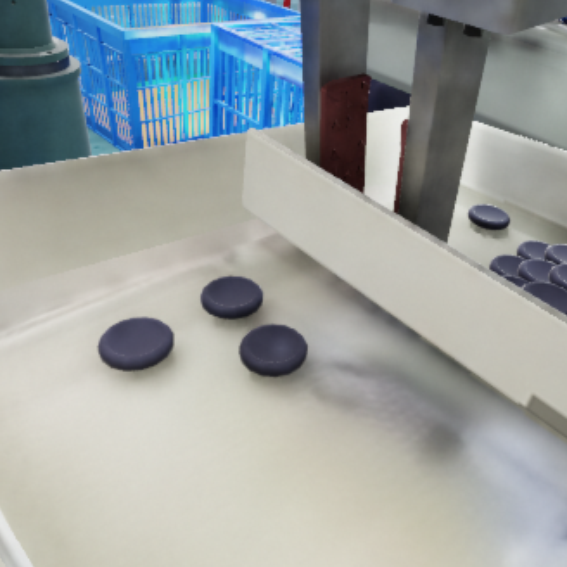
Estimate the camera's range to the dark navy button at [149, 344]. (Unit: millimeters) Just the number. 123
What is the distance between the camera and the point at [222, 204], in millimeters? Just the number. 161
How far into the scene is the point at [529, 374], counting from the camera, in millimeters? Just the number. 109
Checking: how far is the point at [417, 192] from my camera right now, in millimeters? Just the number. 124
Please report the distance between the lens and the point at [426, 130]. (Unit: millimeters) Just the number. 114
